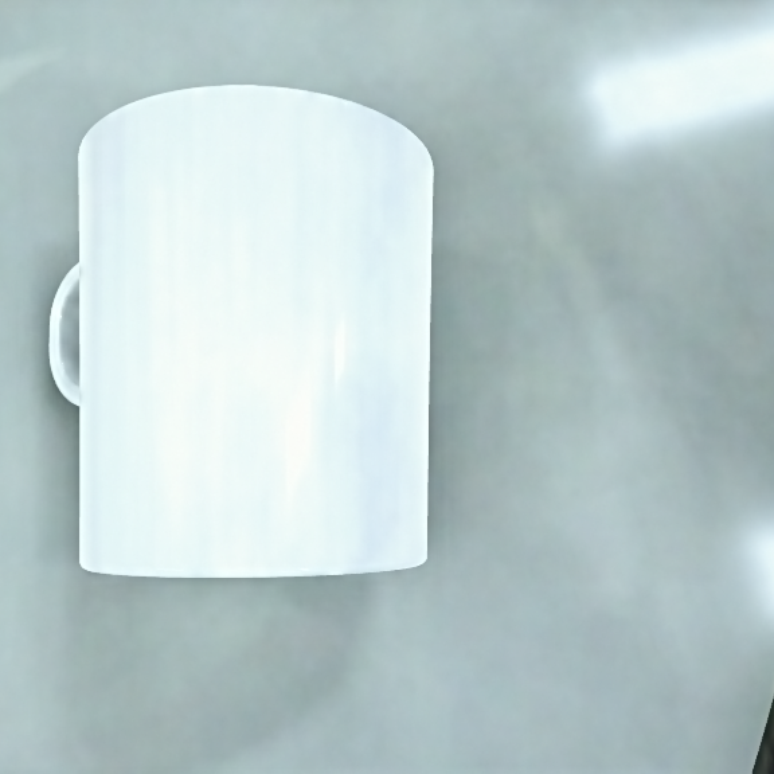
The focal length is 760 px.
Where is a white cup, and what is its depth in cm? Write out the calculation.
Location: (203, 323)
Endpoints: (235, 577), (244, 84)
Span in the image = √((244 − 235)² + (577 − 84)²) = 493 px
True span ≈ 7.9 cm
Depth = focal length × true span / span in the image = 760 × 7.9 / 493 = 12.2 cm
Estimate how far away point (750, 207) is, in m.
0.190
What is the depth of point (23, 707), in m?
0.178
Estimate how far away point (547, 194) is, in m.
0.195
